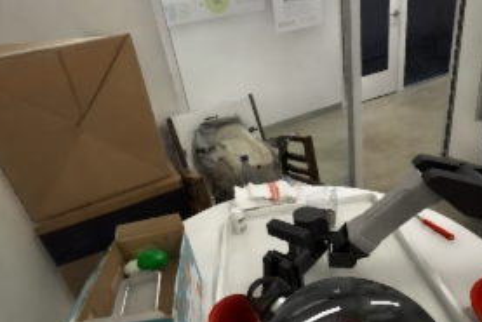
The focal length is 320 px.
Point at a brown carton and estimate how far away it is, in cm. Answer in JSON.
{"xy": [58, 108], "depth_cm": 107.6}
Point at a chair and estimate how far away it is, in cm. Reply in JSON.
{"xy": [239, 107], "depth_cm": 158.7}
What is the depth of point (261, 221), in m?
0.932
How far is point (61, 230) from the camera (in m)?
1.159
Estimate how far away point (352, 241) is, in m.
0.632
